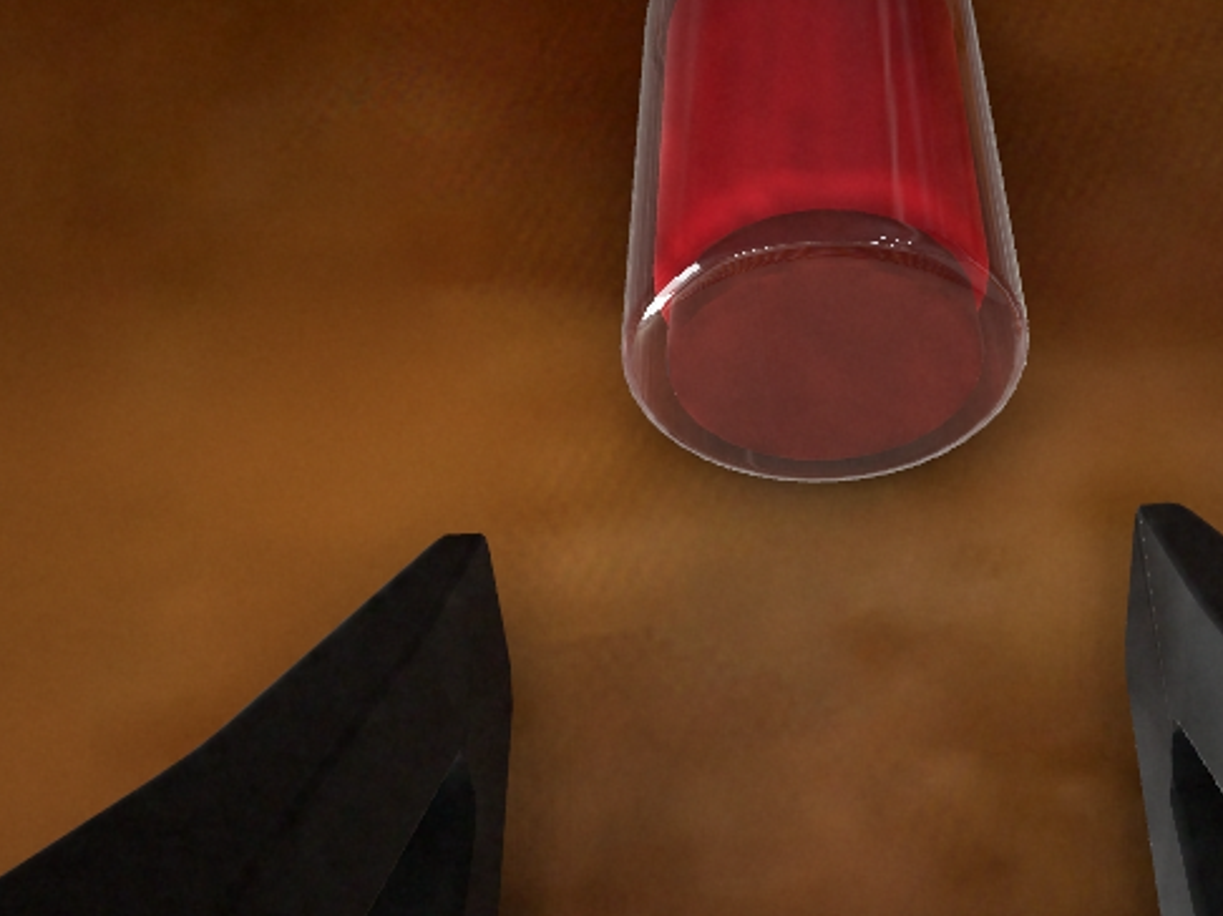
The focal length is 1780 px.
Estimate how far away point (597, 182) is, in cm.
16.2
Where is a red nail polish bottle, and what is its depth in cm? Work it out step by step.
Location: (776, 137)
Edges: (634, 184), (1004, 184)
Apparent size = 1004 - 634 = 370 px
Actual size ~ 2.7 cm
Distance = focal length * actual size / apparent size = 1780 * 2.7 / 370 = 13.0 cm
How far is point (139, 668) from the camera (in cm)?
13.5
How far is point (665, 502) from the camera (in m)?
0.142
